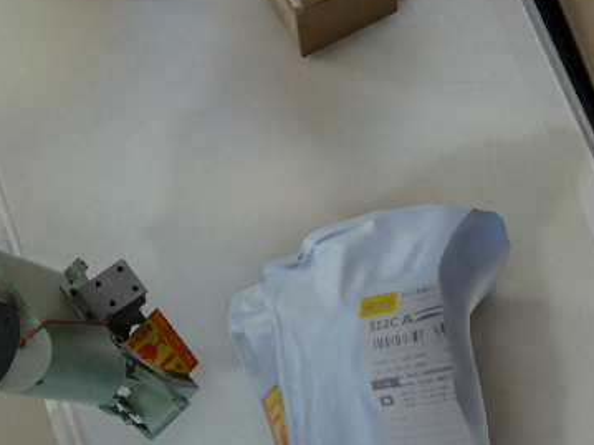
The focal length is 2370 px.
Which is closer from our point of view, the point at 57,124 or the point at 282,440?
the point at 282,440

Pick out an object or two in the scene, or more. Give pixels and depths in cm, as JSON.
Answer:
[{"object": "pale blue plastic mailer bag", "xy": [356, 384], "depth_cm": 143.8}, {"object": "brown box", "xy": [368, 10], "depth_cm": 165.7}]

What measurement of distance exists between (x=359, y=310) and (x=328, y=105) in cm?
24.6

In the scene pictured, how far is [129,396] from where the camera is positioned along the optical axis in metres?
1.45

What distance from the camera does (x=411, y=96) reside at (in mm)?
1655

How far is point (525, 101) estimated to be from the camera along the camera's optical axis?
1648 millimetres

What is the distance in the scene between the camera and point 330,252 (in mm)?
1475

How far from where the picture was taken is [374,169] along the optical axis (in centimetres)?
163.4

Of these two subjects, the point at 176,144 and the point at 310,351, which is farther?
the point at 176,144

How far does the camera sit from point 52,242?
1.63m

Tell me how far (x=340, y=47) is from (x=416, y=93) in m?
0.07

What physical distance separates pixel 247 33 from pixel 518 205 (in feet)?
0.76

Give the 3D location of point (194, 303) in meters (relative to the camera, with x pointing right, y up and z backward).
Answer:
(-0.069, -0.055, -1.602)

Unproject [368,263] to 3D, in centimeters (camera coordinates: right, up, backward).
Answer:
(4.4, -2.6, -146.4)

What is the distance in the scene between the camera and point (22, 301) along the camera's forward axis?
1.33m

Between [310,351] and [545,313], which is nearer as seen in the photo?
[310,351]

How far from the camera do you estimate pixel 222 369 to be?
158.1 cm

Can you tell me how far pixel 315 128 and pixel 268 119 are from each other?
33mm
